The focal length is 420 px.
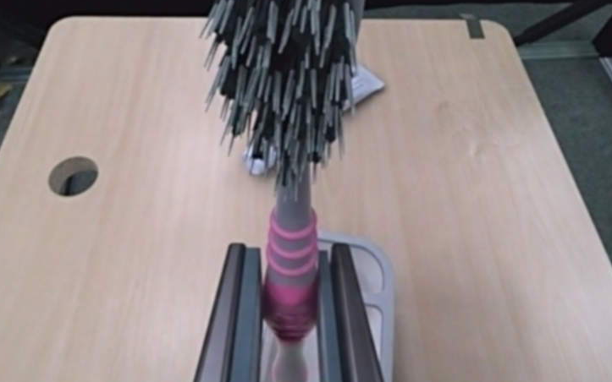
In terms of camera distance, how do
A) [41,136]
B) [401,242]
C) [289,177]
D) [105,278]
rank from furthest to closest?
[41,136]
[401,242]
[105,278]
[289,177]

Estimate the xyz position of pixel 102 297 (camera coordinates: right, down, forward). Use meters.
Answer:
(-0.176, 0.092, 0.352)

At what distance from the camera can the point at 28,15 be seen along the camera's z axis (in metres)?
1.350

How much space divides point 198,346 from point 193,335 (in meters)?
0.010

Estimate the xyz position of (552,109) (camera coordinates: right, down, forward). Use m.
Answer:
(0.756, -0.252, 1.320)

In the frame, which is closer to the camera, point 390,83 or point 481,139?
point 481,139

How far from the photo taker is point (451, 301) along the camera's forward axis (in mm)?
372

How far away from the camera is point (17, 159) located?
418 millimetres

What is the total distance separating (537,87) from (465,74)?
3.348 feet

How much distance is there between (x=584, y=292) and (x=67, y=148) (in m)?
0.521

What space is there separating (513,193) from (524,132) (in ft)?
0.287

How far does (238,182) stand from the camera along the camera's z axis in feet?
1.380

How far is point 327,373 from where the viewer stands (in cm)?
6.9

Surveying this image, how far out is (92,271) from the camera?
363 mm

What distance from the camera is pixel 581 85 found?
4.535ft

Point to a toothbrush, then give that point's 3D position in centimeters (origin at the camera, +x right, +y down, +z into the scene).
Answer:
(284,2), at (-0.2, -1.7, 3.8)

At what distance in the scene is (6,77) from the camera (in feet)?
4.073

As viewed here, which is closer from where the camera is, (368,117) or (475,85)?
(368,117)
